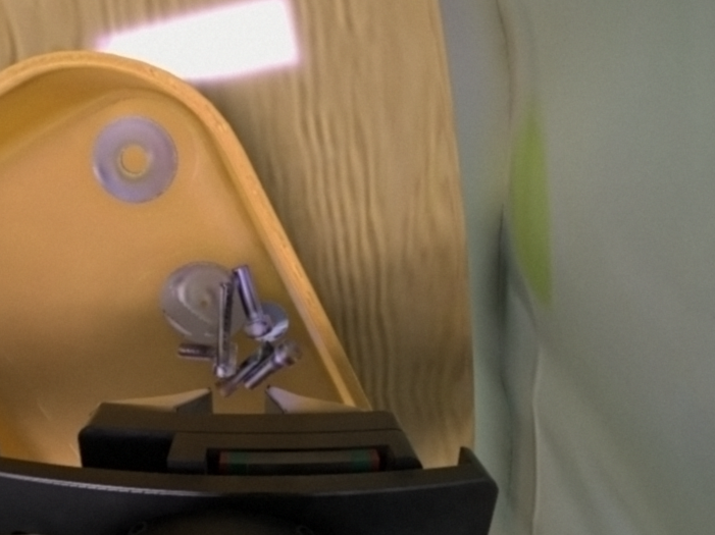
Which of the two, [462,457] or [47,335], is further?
[47,335]

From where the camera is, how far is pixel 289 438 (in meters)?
0.103

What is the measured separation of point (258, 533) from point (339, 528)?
16mm

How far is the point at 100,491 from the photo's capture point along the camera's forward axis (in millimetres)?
81

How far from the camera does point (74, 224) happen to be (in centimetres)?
18.4

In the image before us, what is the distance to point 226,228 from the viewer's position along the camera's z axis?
0.195 metres

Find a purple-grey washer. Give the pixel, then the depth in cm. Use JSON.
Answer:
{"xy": [103, 156], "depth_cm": 17.6}

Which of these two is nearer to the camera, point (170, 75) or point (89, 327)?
point (170, 75)

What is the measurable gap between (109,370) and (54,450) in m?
0.056

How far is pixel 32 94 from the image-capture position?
0.424 ft

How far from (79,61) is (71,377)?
0.142 m

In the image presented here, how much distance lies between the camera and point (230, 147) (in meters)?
0.129

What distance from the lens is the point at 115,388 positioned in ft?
0.684

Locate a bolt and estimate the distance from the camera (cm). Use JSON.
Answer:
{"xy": [223, 370], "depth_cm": 19.7}

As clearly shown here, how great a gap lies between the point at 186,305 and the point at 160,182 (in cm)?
4.8

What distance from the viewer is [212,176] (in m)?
0.188

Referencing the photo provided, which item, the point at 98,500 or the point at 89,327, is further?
the point at 89,327

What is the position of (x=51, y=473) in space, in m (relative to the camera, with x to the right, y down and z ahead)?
(-0.051, 0.038, 0.081)

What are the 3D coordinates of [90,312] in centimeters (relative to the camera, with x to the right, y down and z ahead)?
(-10.3, 2.0, 19.6)
